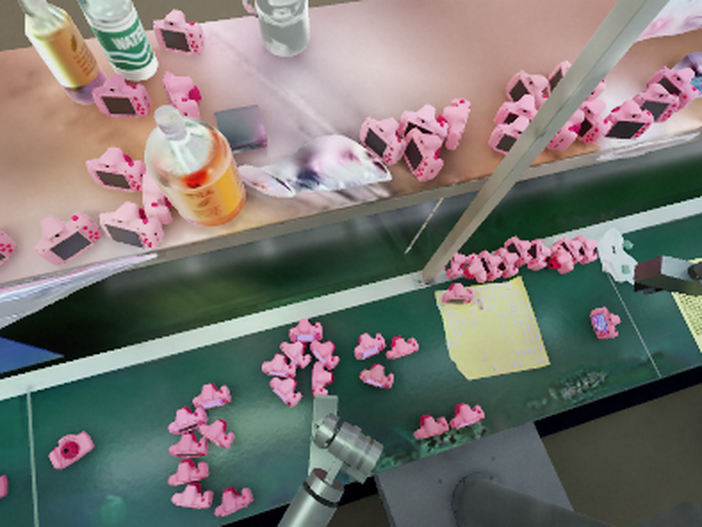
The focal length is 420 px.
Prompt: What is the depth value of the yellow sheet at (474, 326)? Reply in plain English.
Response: Its depth is about 1.10 m.

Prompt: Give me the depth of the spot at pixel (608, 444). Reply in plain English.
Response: I'd say 1.77 m.

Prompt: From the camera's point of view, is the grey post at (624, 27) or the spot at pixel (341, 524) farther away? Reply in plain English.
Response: The spot at pixel (341, 524) is deeper.

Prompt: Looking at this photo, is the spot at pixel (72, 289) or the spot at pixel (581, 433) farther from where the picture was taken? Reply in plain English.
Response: The spot at pixel (581, 433) lies farther out.

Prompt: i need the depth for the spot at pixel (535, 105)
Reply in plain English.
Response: The spot at pixel (535, 105) sits about 0.74 m away.

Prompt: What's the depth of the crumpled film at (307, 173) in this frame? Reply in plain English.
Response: About 0.67 m.

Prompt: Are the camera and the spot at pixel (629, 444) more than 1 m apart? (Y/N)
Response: Y.

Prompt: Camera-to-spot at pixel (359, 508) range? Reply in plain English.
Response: Maybe 1.59 m.

